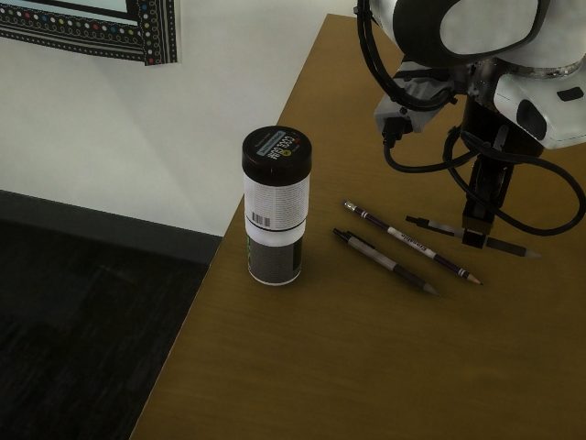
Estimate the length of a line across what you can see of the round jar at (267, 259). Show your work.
Real size ≈ 5.5 cm
Edges: (248, 259), (301, 260)
Apparent size = √((301 - 248)² + (260 - 259)²) = 53 px
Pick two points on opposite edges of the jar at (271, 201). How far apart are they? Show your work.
Real size ≈ 6.1 cm
Edges: (244, 201), (308, 203)
Apparent size = √((308 - 244)² + (203 - 201)²) = 64 px
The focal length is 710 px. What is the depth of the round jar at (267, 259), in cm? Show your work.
Distance from the camera = focal length × real size / apparent size = 710 × 5.5 / 53 = 73.7 cm
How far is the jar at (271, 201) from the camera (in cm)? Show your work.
Distance from the camera = focal length × real size / apparent size = 710 × 6.1 / 64 = 67.7 cm
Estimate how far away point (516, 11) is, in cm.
47.1
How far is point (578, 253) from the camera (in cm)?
78.2
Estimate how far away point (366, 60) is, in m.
0.49
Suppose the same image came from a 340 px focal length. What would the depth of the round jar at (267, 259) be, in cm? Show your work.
Distance from the camera = focal length × real size / apparent size = 340 × 5.5 / 53 = 35.3 cm
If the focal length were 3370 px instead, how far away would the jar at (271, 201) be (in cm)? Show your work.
Distance from the camera = focal length × real size / apparent size = 3370 × 6.1 / 64 = 321.2 cm
